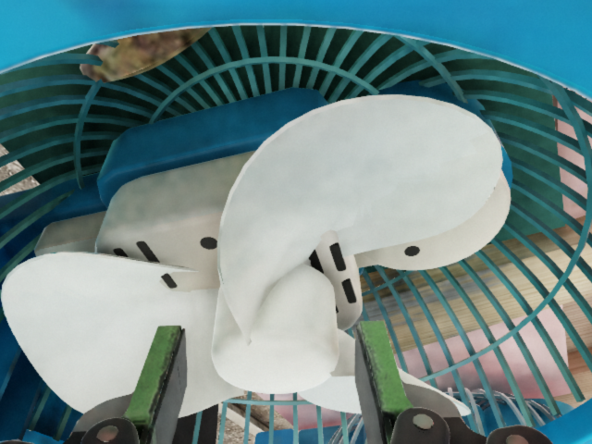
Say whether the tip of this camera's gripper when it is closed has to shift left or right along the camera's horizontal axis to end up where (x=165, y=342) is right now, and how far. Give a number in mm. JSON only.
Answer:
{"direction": "left", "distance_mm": 30}

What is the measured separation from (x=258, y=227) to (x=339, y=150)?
0.092ft

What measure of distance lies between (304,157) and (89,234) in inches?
4.57

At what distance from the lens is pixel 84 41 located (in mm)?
70

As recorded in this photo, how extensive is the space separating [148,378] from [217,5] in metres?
0.096

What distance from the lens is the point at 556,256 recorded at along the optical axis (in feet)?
0.833

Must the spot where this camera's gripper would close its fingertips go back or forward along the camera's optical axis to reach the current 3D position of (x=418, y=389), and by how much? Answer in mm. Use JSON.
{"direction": "back", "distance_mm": 31}

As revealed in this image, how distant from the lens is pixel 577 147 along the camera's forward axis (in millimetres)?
150

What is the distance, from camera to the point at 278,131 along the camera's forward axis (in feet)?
0.325

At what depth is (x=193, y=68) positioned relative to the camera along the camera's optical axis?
180mm

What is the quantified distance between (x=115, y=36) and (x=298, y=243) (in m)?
0.095

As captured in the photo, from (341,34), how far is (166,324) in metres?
0.124

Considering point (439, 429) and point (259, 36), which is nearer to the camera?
point (439, 429)

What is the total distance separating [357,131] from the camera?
0.111 m

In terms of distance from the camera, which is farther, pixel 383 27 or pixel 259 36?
pixel 259 36

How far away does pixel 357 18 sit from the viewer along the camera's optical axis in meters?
0.068

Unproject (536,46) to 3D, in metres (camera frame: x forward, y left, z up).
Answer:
(0.071, -0.035, 0.025)

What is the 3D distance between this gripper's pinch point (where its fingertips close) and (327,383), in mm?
76

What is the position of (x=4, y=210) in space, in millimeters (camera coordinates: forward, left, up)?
(182, 108, 4)

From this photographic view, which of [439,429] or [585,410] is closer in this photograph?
[439,429]

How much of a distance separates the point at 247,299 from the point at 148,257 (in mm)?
45

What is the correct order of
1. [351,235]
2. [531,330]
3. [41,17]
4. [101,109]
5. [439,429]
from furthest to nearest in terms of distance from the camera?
[531,330] → [101,109] → [351,235] → [439,429] → [41,17]

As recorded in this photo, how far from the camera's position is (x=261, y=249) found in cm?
13.4

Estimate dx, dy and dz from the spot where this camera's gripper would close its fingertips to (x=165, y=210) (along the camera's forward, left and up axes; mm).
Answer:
(2, 34, 44)

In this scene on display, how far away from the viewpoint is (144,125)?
0.642 ft

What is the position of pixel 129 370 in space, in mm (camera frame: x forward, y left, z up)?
(187, 63, -56)

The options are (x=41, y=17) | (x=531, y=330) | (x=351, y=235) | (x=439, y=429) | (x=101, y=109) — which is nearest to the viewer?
(x=41, y=17)
